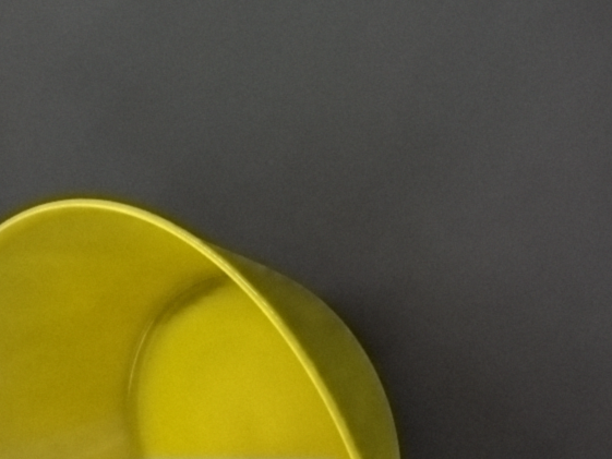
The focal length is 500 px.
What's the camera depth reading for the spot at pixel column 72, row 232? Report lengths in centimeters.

16.3 cm

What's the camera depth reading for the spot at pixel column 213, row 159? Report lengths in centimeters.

24.8 cm

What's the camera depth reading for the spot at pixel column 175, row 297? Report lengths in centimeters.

21.4 cm

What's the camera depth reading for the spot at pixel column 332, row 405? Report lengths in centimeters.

10.2 cm

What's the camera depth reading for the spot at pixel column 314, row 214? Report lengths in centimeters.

22.5 cm

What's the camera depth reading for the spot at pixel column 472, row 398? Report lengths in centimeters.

20.0 cm

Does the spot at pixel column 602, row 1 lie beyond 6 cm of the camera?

Yes

